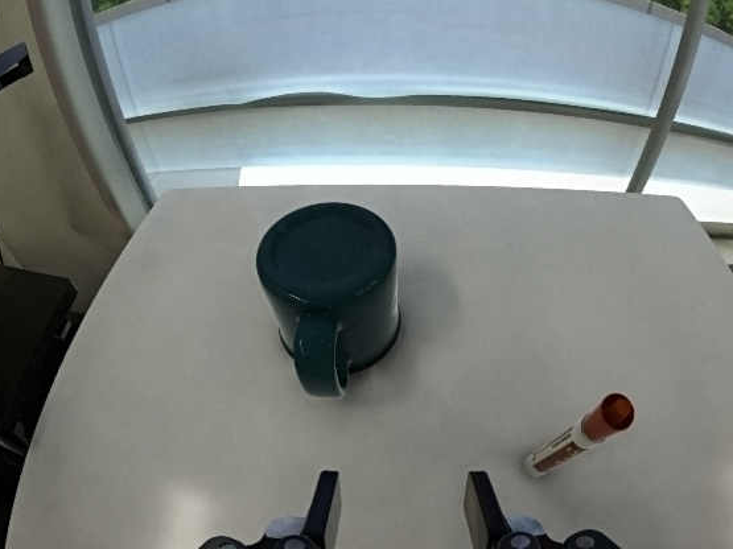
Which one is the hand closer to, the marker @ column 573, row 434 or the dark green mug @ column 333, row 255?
marker

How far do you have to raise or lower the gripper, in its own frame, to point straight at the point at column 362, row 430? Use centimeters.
down by 4.4

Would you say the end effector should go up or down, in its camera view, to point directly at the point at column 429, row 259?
up

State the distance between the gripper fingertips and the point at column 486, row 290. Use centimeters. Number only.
22.6

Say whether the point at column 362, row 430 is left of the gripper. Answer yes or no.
Yes.

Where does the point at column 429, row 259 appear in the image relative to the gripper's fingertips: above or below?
Above.

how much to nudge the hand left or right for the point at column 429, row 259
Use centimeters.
right by 3.1

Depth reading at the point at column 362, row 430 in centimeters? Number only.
23.0

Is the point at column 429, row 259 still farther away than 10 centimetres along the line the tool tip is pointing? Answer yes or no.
Yes.

